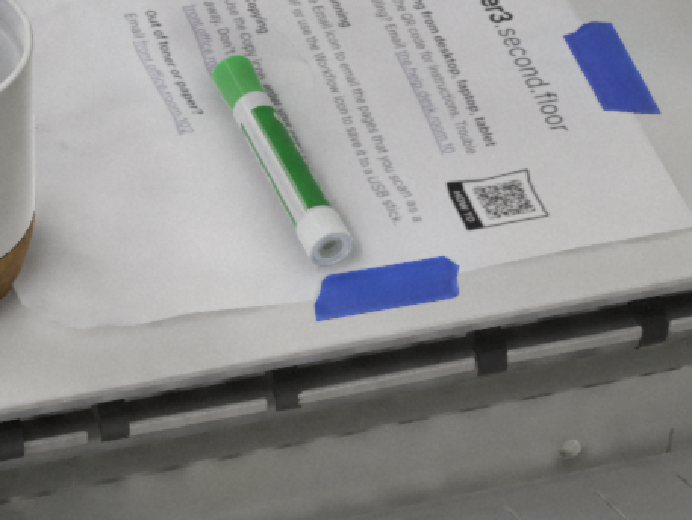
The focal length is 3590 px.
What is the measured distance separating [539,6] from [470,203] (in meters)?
0.136

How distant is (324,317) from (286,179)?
0.066 m

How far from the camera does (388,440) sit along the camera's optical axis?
4.775ft

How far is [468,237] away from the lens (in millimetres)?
1443

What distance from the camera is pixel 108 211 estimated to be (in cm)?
144.3

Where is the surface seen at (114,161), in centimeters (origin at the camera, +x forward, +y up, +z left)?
(146.6, 4.0, 9.4)

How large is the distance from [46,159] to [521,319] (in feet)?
0.675

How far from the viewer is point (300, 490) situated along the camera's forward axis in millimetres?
1458

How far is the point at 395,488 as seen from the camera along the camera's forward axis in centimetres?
147.6

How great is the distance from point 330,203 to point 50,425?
0.144 m

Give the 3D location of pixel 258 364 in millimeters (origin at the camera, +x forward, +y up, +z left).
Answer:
(1388, -40, 34)

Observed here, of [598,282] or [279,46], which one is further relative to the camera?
[279,46]

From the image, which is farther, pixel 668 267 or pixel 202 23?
pixel 202 23

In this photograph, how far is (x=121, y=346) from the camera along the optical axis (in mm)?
1387

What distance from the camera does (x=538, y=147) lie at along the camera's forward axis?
148.8 centimetres

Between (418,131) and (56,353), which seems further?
(418,131)

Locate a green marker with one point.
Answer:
[288,175]

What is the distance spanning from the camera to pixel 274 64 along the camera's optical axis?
151.8 cm
